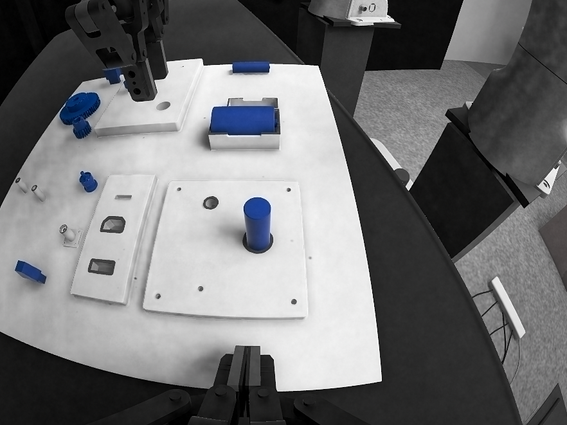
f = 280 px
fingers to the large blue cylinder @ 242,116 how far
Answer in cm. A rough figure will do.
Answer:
roughly 20 cm
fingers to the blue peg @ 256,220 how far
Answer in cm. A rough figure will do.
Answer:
roughly 8 cm
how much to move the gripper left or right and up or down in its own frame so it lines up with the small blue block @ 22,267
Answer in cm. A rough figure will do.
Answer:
18 cm left / 3 cm up
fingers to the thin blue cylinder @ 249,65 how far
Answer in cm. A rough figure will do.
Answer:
roughly 34 cm
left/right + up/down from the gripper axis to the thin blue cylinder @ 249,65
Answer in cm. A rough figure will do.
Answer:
1 cm left / 26 cm up
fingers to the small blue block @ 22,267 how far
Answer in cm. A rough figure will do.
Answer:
roughly 19 cm
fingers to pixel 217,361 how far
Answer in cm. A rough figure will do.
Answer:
roughly 3 cm
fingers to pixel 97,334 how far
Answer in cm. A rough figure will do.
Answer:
roughly 11 cm
